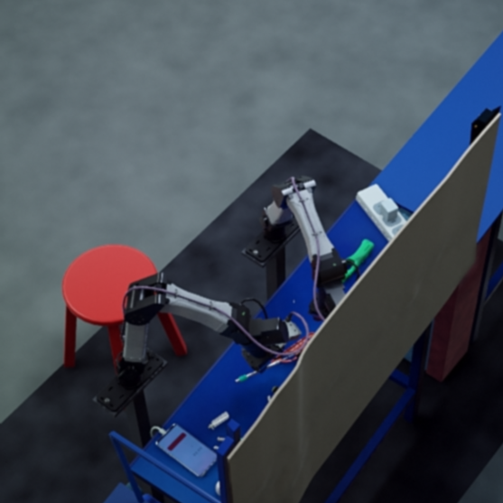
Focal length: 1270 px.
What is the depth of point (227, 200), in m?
4.767
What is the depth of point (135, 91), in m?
5.083
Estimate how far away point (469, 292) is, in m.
4.000
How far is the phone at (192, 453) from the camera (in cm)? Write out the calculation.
Real size: about 15.9 cm
Opposite edges: (164, 432), (210, 467)
Size in pixels = sqrt((210 - 164)^2 + (467 - 432)^2) = 58 px
Distance = focal length * real size / size in pixels = 1270 * 15.9 / 58 = 348.2 cm
